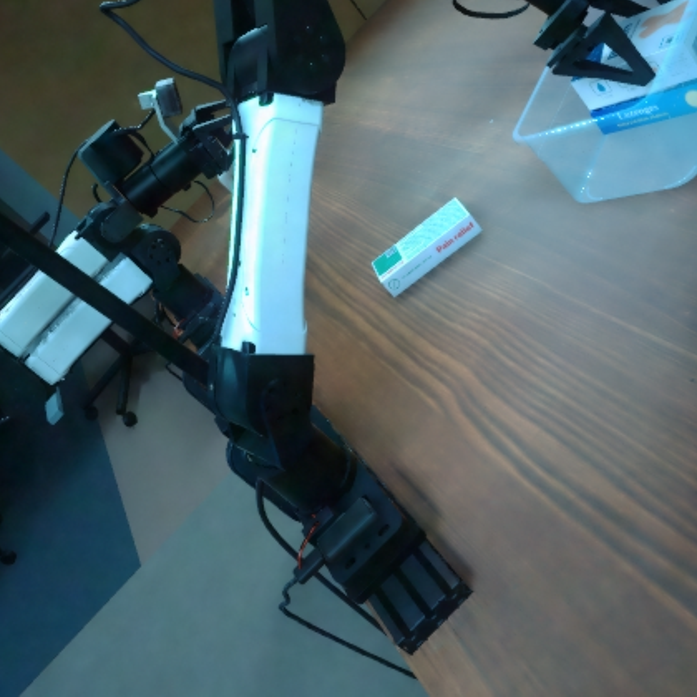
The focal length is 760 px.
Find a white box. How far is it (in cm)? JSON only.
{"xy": [430, 248], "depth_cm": 81.6}
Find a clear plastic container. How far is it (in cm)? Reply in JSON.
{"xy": [583, 146], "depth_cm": 65.6}
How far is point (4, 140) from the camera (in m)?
1.437
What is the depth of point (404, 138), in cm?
109.4
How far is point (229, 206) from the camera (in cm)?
142.7
